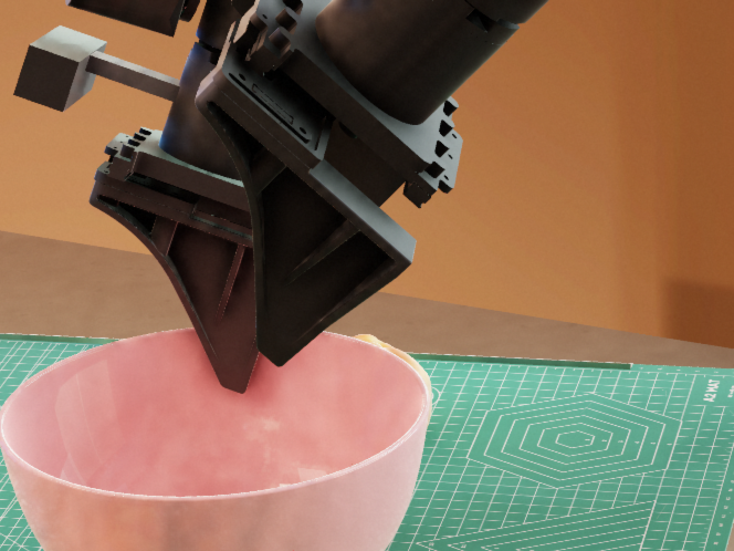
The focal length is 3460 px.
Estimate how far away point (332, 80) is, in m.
1.275
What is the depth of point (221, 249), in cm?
166.9
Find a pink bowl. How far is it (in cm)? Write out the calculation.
Position in the image: (272, 472)
Edge pixels: (10, 477), (414, 487)
Span in pixels = √((414 − 10)² + (487 − 477)²) = 404 px
Actual span ≈ 18.3 cm
Distance from the camera = focal length × actual span ÷ span in pixels = 3460 × 18.3 ÷ 404 = 156.7 cm
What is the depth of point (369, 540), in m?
1.561
